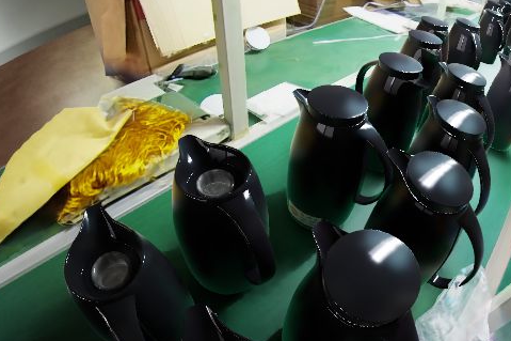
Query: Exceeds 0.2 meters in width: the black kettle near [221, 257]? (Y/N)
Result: N
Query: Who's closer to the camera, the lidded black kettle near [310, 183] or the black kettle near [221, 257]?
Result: black kettle
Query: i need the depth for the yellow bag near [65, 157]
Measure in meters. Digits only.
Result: 0.512
